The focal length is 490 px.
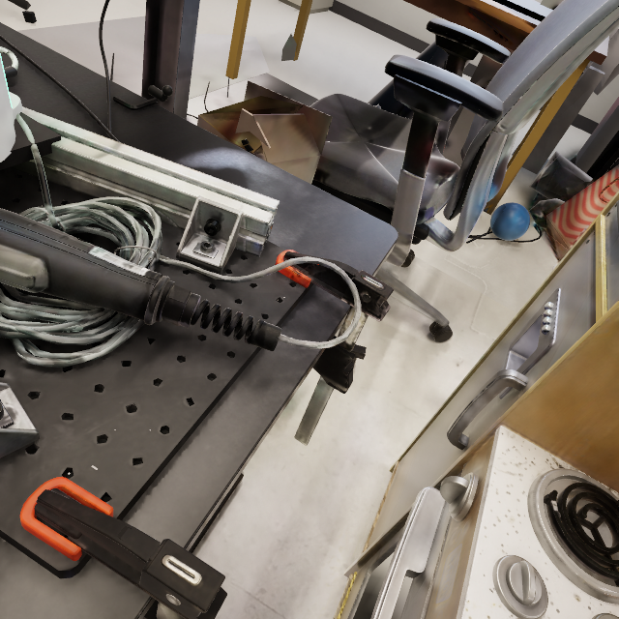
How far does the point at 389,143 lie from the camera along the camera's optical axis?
4.403 ft

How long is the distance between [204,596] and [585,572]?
431mm

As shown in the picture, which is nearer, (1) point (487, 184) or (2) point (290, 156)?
(2) point (290, 156)

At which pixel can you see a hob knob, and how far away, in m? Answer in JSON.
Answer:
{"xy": [521, 575], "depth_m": 0.449}

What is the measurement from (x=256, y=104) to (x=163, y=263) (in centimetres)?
59.7

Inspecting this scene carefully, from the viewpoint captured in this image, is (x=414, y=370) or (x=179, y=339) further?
(x=414, y=370)

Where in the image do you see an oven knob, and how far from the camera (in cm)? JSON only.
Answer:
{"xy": [456, 498], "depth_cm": 56.7}

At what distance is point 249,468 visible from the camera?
3.515ft

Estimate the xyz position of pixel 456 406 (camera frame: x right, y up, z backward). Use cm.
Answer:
(26.7, -17.7, -88.9)

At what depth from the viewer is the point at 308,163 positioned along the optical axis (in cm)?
96.8

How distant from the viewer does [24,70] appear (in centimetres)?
58.3

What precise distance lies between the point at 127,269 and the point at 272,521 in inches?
32.48

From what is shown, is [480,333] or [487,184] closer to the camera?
[487,184]

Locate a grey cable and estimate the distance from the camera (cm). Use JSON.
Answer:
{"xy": [13, 331], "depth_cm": 30.0}

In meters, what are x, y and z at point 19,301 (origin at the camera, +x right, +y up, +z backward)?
(-0.199, 0.006, -0.334)

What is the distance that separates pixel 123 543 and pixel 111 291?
0.156 meters

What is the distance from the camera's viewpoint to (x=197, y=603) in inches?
8.34

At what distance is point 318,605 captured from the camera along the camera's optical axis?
91.9 cm

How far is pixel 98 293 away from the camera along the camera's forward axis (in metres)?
0.313

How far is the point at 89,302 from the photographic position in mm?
319
